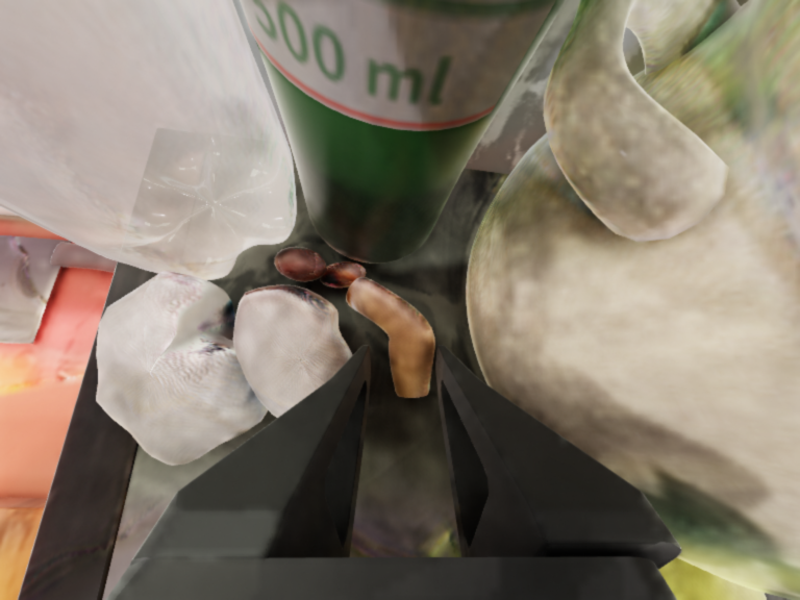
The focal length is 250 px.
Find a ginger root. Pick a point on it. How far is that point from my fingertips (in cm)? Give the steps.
Where the fingertips would meet: at (403, 357), depth ≈ 11.4 cm
Ginger root: at (363, 291), depth ≈ 11.7 cm
Forward = object depth - fingertip depth = 11.7 - 11.4 = 0.3 cm
Right of the fingertips ≈ -1.9 cm
Down from the fingertips ≈ -2.9 cm
Distance = √(forward² + right² + down²) = √(0.3² + (-1.9)² + (-2.9)²) = 3.5 cm
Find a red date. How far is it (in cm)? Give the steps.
Location: (292, 259)
Edges: (275, 261), (325, 267)
Span in the image = √((325 - 275)² + (267 - 261)²) = 50 px
True span ≈ 2.2 cm
Distance = focal length · true span / span in the image = 250 · 2.2 / 50 = 11.0 cm
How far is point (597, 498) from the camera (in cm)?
3.8
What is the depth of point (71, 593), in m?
0.09
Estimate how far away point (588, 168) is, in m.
0.04
